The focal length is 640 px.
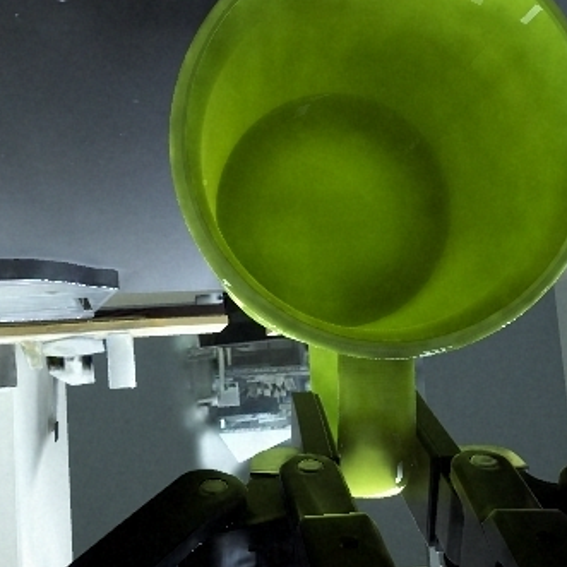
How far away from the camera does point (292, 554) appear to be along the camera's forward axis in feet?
0.383

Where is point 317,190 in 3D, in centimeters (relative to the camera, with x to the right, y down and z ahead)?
(1.1, -3.0, 21.5)

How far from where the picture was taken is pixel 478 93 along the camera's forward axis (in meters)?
0.166

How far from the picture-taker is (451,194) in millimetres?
206

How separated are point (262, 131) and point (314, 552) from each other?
5.90 inches

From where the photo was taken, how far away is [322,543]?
0.298ft

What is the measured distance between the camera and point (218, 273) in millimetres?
124

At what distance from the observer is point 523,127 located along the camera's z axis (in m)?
0.153

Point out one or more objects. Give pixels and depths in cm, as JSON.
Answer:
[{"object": "mug", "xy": [420, 206], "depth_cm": 21.6}]

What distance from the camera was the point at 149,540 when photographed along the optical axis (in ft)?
0.321

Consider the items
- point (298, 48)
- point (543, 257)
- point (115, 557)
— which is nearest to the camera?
point (115, 557)

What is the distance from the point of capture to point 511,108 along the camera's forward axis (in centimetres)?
15.6

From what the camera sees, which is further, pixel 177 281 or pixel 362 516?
pixel 177 281

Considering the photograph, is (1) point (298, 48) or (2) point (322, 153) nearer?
(1) point (298, 48)

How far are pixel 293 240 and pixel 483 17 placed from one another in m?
0.091

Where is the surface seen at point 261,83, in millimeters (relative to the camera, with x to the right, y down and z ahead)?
(-6, -53, 176)

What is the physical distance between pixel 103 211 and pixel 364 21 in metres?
0.286
